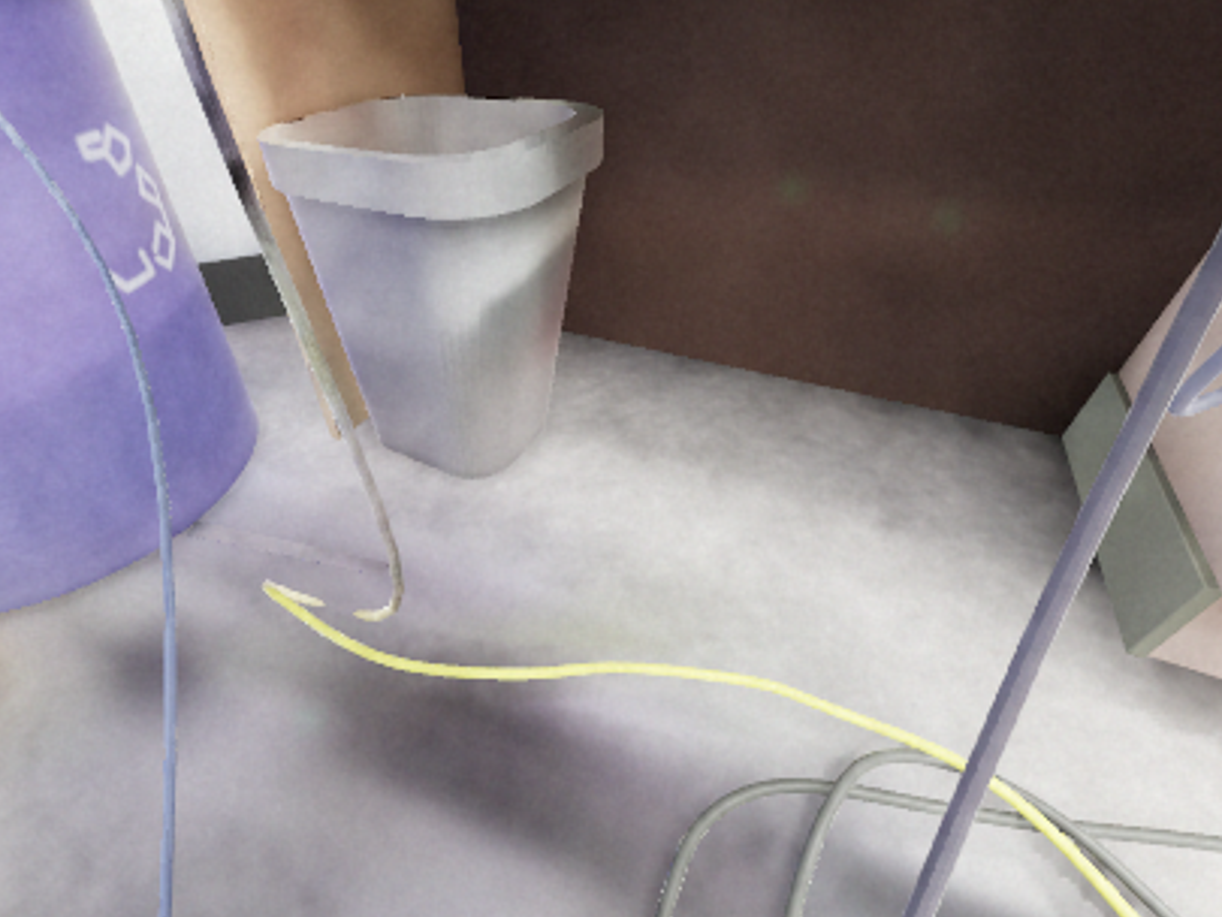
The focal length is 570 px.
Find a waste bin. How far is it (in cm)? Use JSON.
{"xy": [484, 185], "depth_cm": 44.1}
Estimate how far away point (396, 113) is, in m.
0.666
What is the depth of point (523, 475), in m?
0.720
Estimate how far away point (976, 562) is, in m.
0.591
